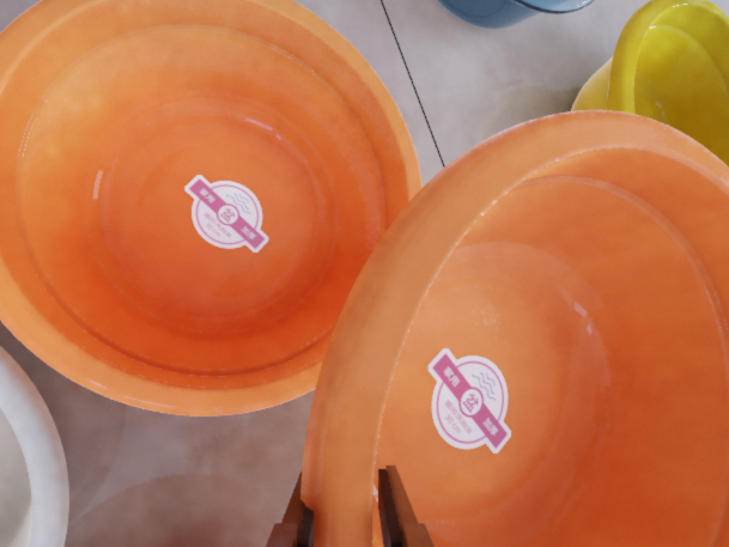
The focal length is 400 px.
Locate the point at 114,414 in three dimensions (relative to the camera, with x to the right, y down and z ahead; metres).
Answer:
(-0.214, 0.121, 0.328)

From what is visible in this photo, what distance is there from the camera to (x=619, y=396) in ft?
0.989

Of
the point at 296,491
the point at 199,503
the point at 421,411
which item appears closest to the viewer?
the point at 296,491

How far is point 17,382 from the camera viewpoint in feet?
0.710

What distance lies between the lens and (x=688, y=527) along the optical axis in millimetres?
249

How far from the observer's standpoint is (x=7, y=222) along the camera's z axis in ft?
0.746

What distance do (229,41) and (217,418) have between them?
32.0 cm

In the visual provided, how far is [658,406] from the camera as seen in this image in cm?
28.3

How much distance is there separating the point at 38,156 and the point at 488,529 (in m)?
0.396

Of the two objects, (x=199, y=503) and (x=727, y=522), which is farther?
(x=199, y=503)

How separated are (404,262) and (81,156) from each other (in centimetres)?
30.0

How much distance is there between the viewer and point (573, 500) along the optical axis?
0.289m

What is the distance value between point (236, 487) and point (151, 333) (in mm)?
172

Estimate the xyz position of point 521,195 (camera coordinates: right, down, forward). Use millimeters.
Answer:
(80, -40, 209)

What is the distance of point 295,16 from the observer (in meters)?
0.286

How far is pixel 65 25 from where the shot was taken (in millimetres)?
232

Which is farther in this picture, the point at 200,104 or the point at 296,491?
the point at 200,104
